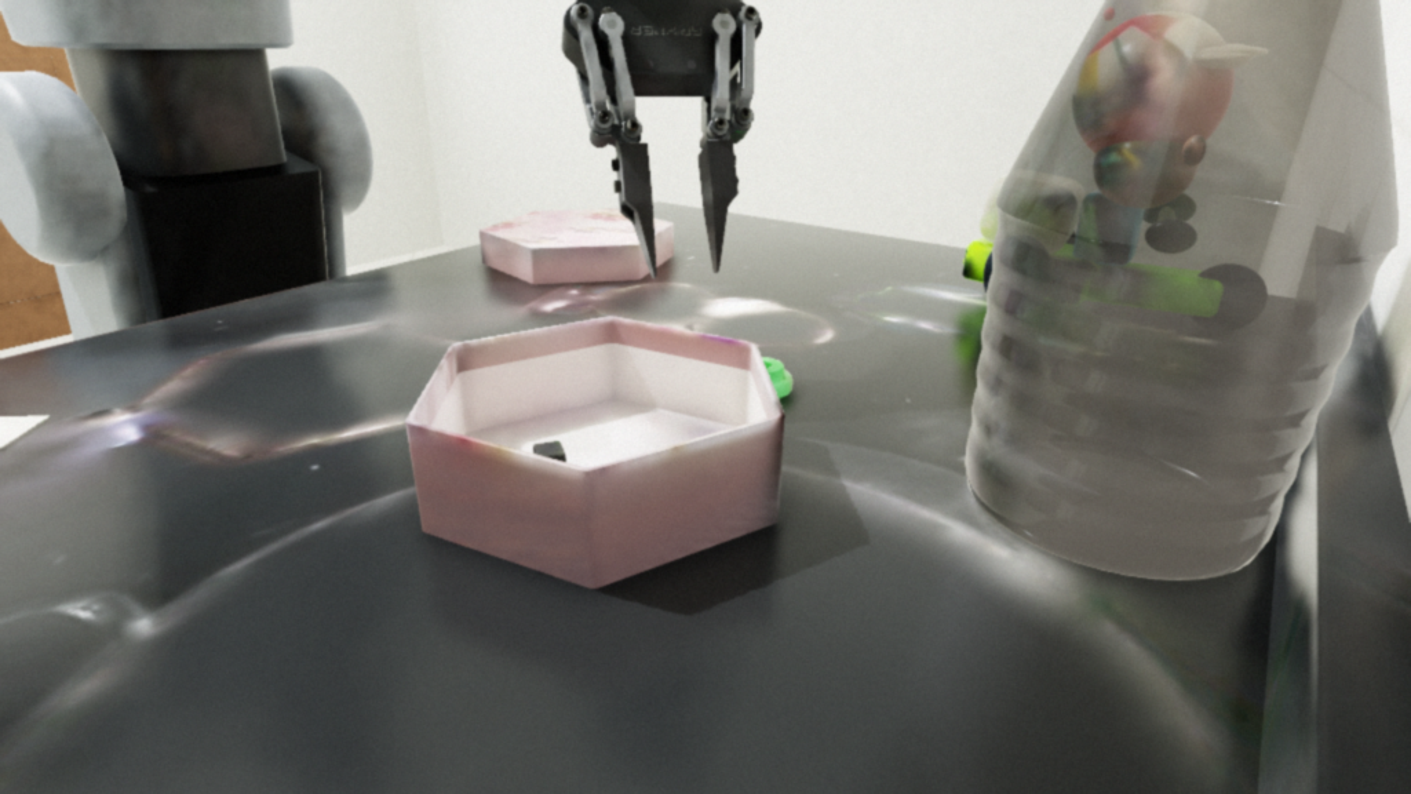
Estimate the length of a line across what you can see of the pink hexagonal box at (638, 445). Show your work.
True size ≈ 13.3 cm
Edges: (414, 485), (785, 420)
Size in pixels = √((785 − 414)² + (485 − 420)²) = 377 px
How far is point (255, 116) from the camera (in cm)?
67.1
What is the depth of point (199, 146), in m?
0.642
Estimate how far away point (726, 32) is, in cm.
36.6
